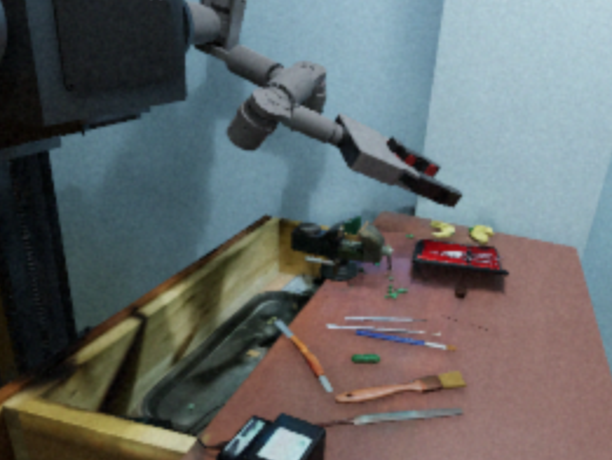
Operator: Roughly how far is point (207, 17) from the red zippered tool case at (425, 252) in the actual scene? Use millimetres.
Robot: 735 millimeters
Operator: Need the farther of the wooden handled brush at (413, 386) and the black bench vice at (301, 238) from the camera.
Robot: the black bench vice
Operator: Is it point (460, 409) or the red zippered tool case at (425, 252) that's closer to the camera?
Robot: point (460, 409)
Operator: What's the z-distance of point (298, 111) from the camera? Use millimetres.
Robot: 893 millimeters
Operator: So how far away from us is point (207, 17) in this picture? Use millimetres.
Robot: 1160 millimeters
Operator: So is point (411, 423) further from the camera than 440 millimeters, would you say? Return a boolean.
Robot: true
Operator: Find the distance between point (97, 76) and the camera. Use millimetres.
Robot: 884 millimeters
